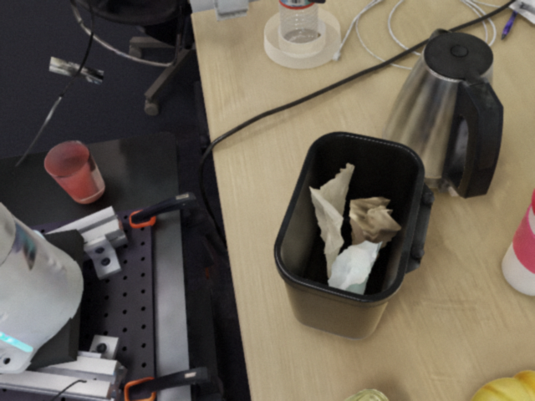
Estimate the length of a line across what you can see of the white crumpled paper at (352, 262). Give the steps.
True size ≈ 3.9 cm
Edges: (337, 257), (371, 269)
Size in pixels = √((371 - 337)² + (269 - 257)²) = 36 px
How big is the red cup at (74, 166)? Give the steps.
True size ≈ 10.1 cm
Edges: (55, 146), (101, 195)
Size in pixels = √((101 - 55)² + (195 - 146)²) = 67 px
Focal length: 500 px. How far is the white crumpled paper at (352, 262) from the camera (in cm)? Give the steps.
Distance from the camera = focal length × true size / size in pixels = 500 × 3.9 / 36 = 54.2 cm
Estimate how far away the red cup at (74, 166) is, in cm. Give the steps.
Distance from the camera = focal length × true size / size in pixels = 500 × 10.1 / 67 = 75.4 cm
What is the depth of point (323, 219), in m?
0.56
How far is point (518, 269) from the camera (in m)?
0.59
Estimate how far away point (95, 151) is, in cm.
85.3
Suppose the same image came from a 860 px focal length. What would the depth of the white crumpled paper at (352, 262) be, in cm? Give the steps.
Distance from the camera = focal length × true size / size in pixels = 860 × 3.9 / 36 = 93.2 cm
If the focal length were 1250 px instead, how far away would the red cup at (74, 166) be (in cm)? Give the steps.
Distance from the camera = focal length × true size / size in pixels = 1250 × 10.1 / 67 = 188.4 cm
